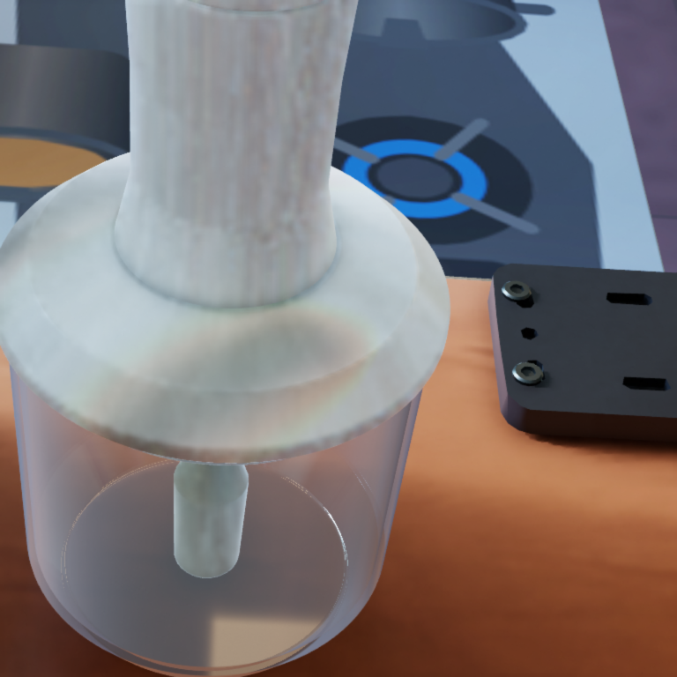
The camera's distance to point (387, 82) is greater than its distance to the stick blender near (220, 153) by 386mm.
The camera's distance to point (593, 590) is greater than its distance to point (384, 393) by 102mm.
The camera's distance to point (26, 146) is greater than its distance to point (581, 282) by 118mm.
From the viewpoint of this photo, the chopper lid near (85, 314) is 388mm away.
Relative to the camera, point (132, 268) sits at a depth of 392mm.
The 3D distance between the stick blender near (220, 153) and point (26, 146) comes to 346mm.
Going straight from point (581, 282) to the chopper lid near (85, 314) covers 230mm.
